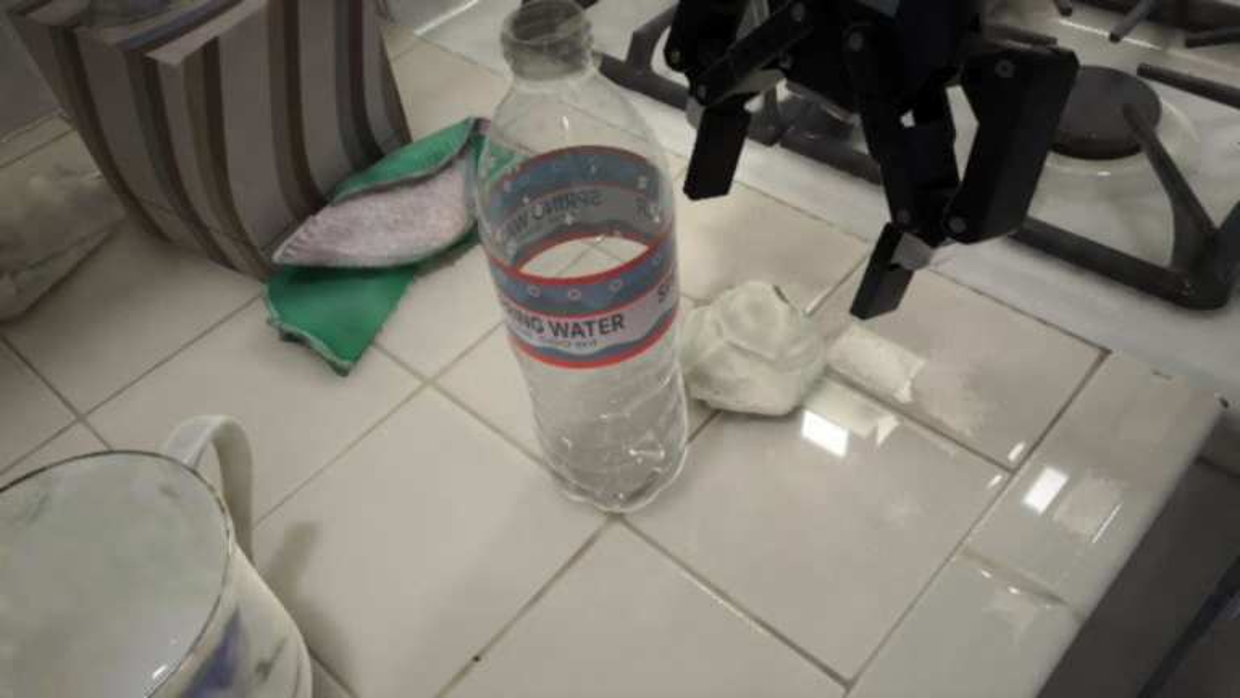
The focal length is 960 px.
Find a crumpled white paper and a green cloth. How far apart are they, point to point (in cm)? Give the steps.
Crumpled white paper: pixel (753, 322), depth ≈ 39.4 cm
Green cloth: pixel (341, 312), depth ≈ 44.8 cm
Offset in the image plane ≈ 18.6 cm
Depth offset = 44.8 - 39.4 = 5.4 cm
Distance = sqrt(offset in the image plane^2 + depth offset^2) = sqrt(18.6^2 + 5.4^2) = 19.4 cm
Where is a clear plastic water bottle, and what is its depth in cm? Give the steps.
Location: (611, 238)
Edges: (486, 261), (677, 250)
Span in the image = sqrt((677 - 486)^2 + (261 - 250)^2) = 191 px
Physical span ≈ 5.8 cm
Depth = focal length * physical span / span in the image = 960 * 5.8 / 191 = 29.2 cm
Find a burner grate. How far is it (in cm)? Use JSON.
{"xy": [1211, 264], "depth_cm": 41.8}
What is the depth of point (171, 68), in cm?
38.0
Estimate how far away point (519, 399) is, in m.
0.42
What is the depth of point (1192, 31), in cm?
57.8
